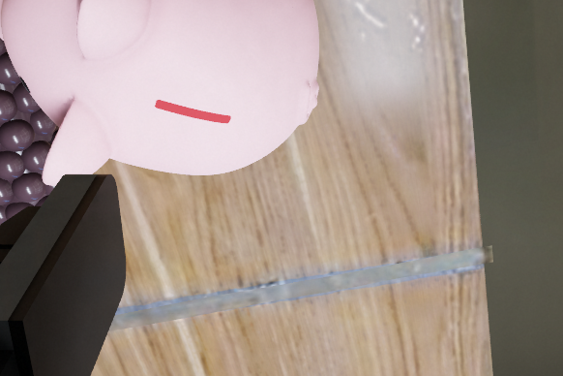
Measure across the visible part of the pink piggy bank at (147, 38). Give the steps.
Physical span ~ 13.2 cm
Opposite edges: (5, 48), (318, 26)
Span in the image = sqrt((318 - 5)**2 + (48 - 26)**2) = 314 px
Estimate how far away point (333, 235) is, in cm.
47.1
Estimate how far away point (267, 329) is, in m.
0.51
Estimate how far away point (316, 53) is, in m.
0.33
